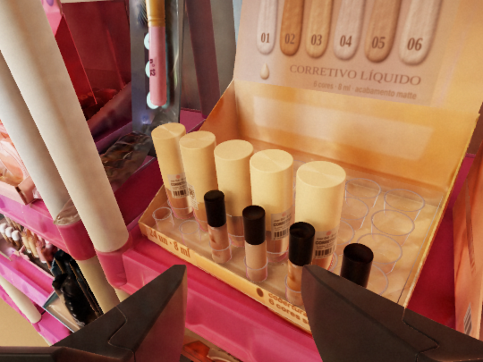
How far left or right, up or down, and forward or back must the fingertips move to reach the surface at (133, 46)?
10.4 cm left; 12.2 cm up; 33.0 cm forward.
Quick one: gripper-relative move to the surface at (31, 34), all three components?
11.1 cm left; 9.2 cm up; 10.3 cm forward.
how much to nudge the hand left or right for the surface at (456, 190)
20.7 cm right.
Report fingertip-to-black capped tester at (223, 243) range.
14.6 cm.
How far does the hand have to reach forward to get level with the surface at (456, 190)?
19.7 cm.
